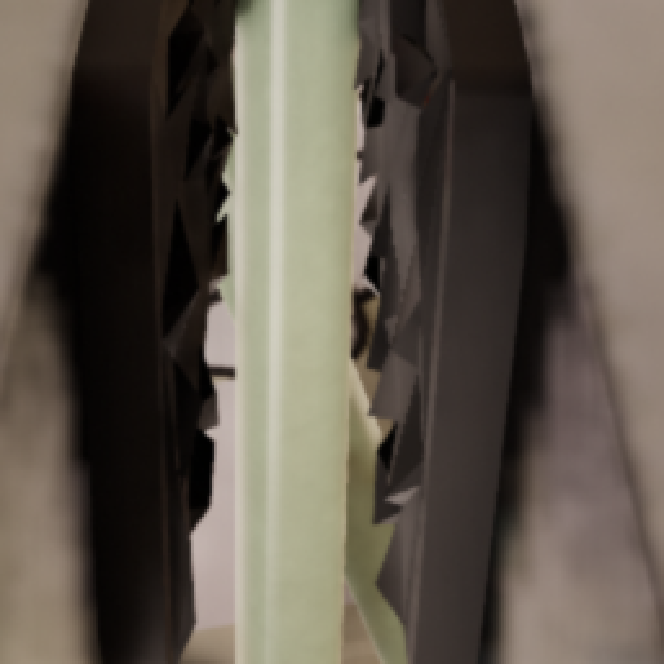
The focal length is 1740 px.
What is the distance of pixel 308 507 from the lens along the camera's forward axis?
110mm

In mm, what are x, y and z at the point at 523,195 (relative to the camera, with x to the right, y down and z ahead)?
(5, -3, 43)

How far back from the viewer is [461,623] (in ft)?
0.17

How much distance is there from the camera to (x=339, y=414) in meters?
0.11

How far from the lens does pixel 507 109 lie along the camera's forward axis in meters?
0.04

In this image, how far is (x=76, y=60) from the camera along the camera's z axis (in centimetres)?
4.3

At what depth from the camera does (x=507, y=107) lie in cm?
4.3

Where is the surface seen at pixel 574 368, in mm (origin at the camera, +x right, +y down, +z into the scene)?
(5, 1, 36)

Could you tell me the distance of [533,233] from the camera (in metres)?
0.04

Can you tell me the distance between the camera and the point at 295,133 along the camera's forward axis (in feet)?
0.30

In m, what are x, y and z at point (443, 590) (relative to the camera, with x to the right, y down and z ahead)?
(0.003, 0.008, 0.052)

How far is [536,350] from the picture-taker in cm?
4.2

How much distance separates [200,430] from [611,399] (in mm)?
30
